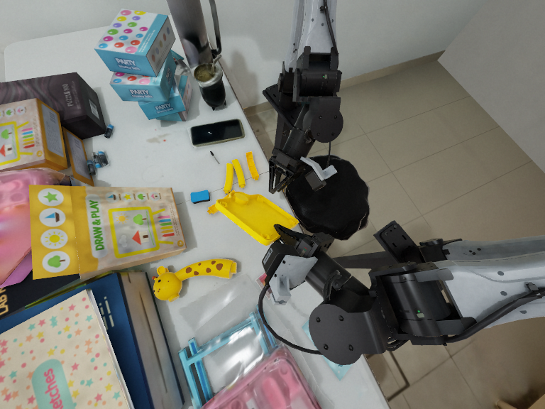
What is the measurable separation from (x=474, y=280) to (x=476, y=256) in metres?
0.207

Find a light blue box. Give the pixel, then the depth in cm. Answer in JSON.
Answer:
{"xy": [157, 92], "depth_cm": 48.7}

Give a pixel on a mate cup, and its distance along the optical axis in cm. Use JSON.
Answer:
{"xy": [208, 91], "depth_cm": 57.0}

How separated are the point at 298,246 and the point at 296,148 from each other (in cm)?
21.5

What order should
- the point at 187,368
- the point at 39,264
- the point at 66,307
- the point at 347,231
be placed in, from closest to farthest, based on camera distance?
1. the point at 39,264
2. the point at 66,307
3. the point at 187,368
4. the point at 347,231

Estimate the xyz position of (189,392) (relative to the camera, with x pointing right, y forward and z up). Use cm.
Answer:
(-17.1, 38.8, -38.9)

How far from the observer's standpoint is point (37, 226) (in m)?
0.311

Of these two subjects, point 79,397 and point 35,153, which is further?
point 35,153

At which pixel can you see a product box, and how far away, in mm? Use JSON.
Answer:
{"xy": [78, 242], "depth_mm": 338}

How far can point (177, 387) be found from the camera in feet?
1.297

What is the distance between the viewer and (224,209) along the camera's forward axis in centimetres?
33.0

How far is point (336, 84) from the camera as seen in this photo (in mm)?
360

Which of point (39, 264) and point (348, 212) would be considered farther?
point (348, 212)

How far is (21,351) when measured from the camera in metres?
0.318

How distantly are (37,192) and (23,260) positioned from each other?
0.140 metres

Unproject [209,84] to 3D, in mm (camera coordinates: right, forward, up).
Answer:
(-182, 541, 348)

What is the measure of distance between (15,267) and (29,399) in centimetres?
21.8

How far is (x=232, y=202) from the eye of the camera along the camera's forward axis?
0.396 metres

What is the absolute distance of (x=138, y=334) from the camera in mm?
359

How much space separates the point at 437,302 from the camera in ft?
0.682
